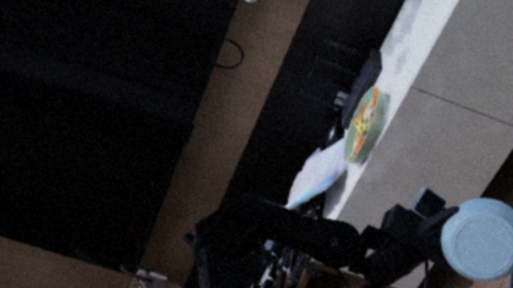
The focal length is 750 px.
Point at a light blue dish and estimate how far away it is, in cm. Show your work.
Position in the image: (477, 252)
Endpoints: (459, 273), (511, 207)
Size in pixels = √((511 - 459)² + (273 - 207)²) = 84 px
Real size ≈ 11.5 cm
Distance = focal length × real size / size in pixels = 750 × 11.5 / 84 = 102.7 cm
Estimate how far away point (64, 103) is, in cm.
207.5
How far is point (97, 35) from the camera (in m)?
1.947
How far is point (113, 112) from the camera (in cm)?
208.9
